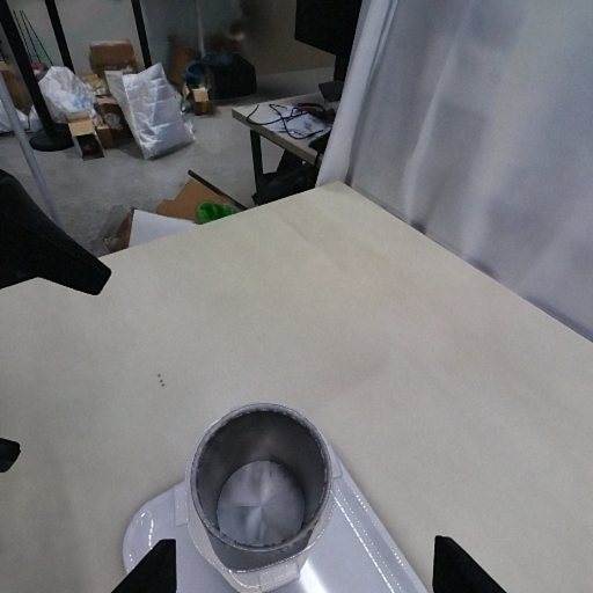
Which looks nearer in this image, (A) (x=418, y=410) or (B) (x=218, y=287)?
(A) (x=418, y=410)

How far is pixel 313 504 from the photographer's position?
200 mm

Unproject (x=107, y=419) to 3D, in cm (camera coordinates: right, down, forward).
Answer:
(-20.1, 13.1, 37.1)

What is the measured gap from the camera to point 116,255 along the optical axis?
0.558 meters

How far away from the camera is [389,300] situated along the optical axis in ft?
1.707

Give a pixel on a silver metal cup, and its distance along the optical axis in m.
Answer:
(272, 482), 0.231 m

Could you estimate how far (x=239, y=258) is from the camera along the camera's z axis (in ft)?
1.865

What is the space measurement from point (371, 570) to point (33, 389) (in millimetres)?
389

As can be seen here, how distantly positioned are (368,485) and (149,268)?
425 millimetres

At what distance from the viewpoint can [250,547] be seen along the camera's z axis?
0.151 m

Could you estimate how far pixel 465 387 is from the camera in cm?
42.3

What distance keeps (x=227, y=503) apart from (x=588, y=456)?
38.7cm

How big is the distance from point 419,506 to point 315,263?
1.178ft

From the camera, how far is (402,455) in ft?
1.186

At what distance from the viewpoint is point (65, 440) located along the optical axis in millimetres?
353

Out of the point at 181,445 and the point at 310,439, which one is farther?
the point at 181,445

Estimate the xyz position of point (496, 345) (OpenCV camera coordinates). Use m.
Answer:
(0.269, 0.066, 0.471)

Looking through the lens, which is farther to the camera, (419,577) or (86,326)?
(86,326)
